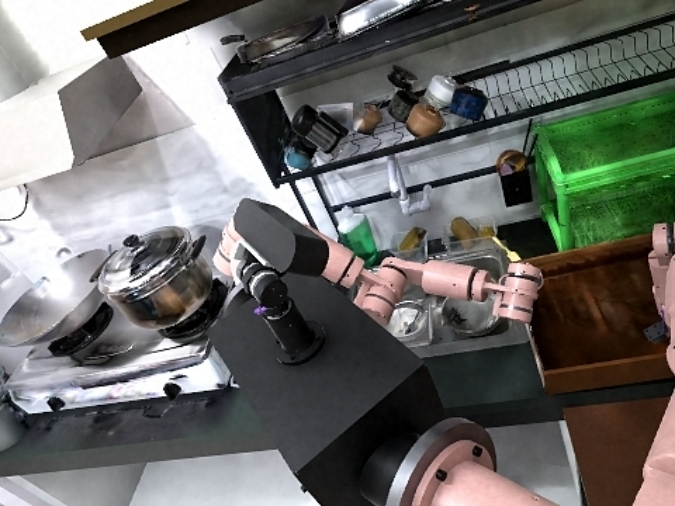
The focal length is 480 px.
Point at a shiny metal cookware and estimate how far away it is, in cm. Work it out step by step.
Location: (125, 264)
Opposite edges: (98, 287), (185, 229)
Apparent size = √((185 − 98)² + (287 − 229)²) = 105 px
True size ≈ 27.2 cm
Depth = focal length × true size ÷ apparent size = 480 × 27.2 ÷ 105 = 124.3 cm
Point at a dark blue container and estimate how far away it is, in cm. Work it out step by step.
Location: (473, 100)
Opposite edges: (451, 97), (484, 108)
Apparent size = √((484 − 451)² + (108 − 97)²) = 35 px
True size ≈ 7.6 cm
Depth = focal length × true size ÷ apparent size = 480 × 7.6 ÷ 35 = 104.2 cm
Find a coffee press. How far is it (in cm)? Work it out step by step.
Location: (331, 137)
Opposite edges: (296, 112), (344, 146)
Apparent size = √((344 − 296)² + (146 − 112)²) = 59 px
True size ≈ 13.5 cm
Depth = focal length × true size ÷ apparent size = 480 × 13.5 ÷ 59 = 109.8 cm
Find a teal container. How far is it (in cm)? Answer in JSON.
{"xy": [297, 155], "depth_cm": 113.7}
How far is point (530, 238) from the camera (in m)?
1.454
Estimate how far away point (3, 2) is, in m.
1.229
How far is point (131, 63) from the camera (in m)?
1.305
